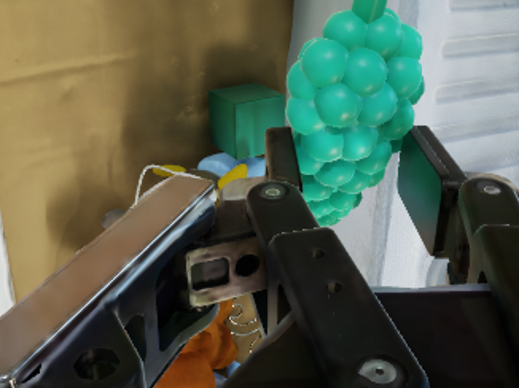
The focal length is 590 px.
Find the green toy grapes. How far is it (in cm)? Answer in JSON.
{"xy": [360, 45], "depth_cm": 14.8}
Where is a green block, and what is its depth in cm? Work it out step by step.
Location: (250, 113)
Edge pixels: (210, 121), (284, 121)
Apparent size = 284 - 210 = 74 px
Physical size: about 3.9 cm
Depth = focal length * physical size / apparent size = 590 * 3.9 / 74 = 31.1 cm
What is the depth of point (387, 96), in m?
0.15
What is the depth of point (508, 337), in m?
0.09
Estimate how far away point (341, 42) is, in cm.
14.8
